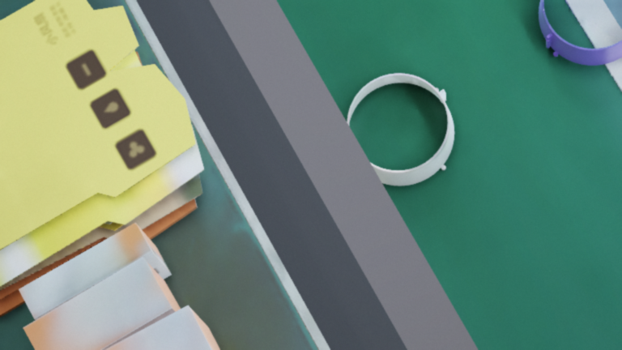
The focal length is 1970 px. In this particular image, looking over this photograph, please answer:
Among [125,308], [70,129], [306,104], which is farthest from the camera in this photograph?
[70,129]

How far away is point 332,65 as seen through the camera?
7.650 feet

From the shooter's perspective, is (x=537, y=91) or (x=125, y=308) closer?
(x=125, y=308)

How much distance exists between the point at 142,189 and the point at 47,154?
0.386ft

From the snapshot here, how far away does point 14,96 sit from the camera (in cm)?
229.0

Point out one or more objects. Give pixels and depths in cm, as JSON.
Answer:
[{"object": "white ring", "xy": [408, 179], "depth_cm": 227.0}, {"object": "purple ring", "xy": [557, 40], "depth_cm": 227.0}]

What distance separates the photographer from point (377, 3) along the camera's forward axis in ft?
7.69

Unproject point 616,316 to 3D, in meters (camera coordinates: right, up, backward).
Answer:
(0.346, -0.160, -2.233)

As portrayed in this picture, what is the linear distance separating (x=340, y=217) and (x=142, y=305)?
116.4 centimetres

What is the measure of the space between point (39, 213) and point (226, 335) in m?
0.26

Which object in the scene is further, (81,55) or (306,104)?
(81,55)

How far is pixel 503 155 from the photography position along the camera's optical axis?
90.07 inches

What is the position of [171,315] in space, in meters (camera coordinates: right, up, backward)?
(-0.150, -0.150, -2.112)

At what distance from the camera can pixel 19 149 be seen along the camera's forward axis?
2.27 meters

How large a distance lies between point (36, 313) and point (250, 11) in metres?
1.19

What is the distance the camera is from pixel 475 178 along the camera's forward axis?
7.496 feet

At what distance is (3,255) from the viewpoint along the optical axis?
2256mm

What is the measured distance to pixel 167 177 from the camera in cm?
225.9
